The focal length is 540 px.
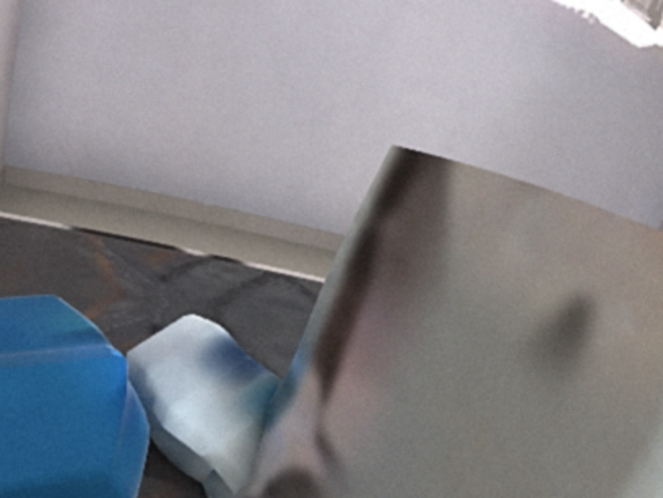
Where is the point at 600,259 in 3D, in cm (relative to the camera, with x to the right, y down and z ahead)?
(11.2, 0.2, 20.5)

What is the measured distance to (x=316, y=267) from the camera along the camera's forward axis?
198.2 centimetres

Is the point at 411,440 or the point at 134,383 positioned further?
the point at 134,383

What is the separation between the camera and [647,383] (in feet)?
0.623

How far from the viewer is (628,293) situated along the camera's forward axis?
19.7 cm

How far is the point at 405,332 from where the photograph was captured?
279mm

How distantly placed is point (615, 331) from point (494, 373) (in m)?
0.063

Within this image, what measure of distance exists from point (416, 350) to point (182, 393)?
186mm

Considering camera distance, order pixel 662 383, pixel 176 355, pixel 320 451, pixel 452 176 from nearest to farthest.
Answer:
pixel 662 383 < pixel 452 176 < pixel 320 451 < pixel 176 355

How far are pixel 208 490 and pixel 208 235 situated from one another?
1.578 metres

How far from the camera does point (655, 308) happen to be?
18.8cm

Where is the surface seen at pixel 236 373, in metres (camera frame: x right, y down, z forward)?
(-0.070, 0.091, 0.385)

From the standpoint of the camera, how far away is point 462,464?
244mm

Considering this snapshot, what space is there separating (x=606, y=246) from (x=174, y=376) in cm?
31.1

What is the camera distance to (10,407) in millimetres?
240

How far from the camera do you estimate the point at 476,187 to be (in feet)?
0.817

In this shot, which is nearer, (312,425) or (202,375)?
(312,425)
